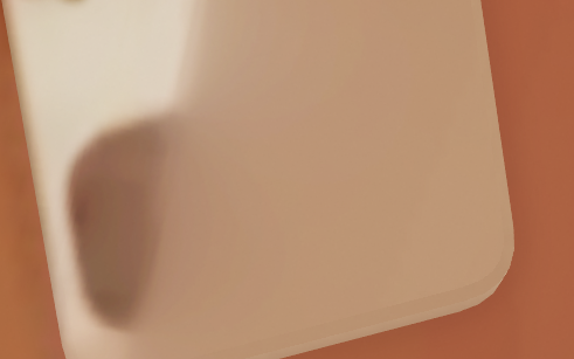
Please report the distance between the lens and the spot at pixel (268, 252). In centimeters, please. 37.8 centimetres
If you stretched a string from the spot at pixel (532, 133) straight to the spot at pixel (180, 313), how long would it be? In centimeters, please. 7.0 centimetres
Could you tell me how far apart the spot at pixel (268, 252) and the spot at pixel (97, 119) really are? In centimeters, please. 3.6 centimetres
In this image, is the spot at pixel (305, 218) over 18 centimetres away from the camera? yes
